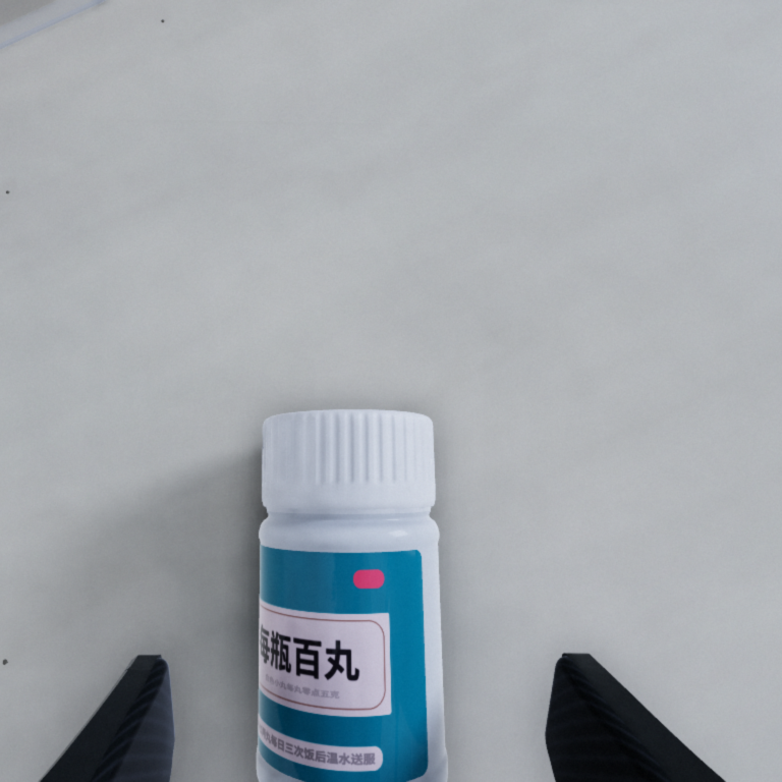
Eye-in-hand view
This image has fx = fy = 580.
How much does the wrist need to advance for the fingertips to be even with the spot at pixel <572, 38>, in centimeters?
10.0
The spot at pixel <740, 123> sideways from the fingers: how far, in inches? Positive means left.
-4.0
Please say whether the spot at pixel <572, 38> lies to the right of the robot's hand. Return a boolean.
true
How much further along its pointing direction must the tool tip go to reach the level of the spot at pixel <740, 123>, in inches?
3.4
